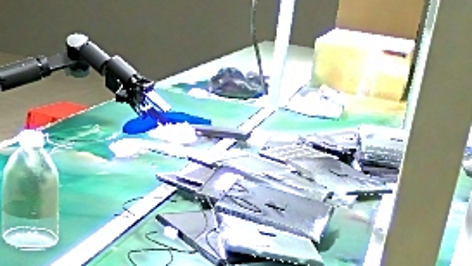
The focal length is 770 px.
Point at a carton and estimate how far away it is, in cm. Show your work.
Pixel: (343, 59)
Opposite edges: (313, 56), (409, 72)
Span in the image = sqrt((409 - 313)^2 + (72 - 56)^2) = 97 px
True span: about 37.2 cm
Depth = focal length * true span / span in the image = 770 * 37.2 / 97 = 295.3 cm
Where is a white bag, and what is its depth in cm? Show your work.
Pixel: (312, 107)
Opposite edges: (297, 95), (344, 109)
Span in the image = sqrt((344 - 297)^2 + (109 - 95)^2) = 49 px
True span: about 16.0 cm
Depth = focal length * true span / span in the image = 770 * 16.0 / 49 = 251.4 cm
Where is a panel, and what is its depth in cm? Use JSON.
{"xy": [315, 218], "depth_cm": 141.1}
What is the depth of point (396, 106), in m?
2.90
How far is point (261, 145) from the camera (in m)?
2.04
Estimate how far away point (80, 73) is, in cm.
199.5
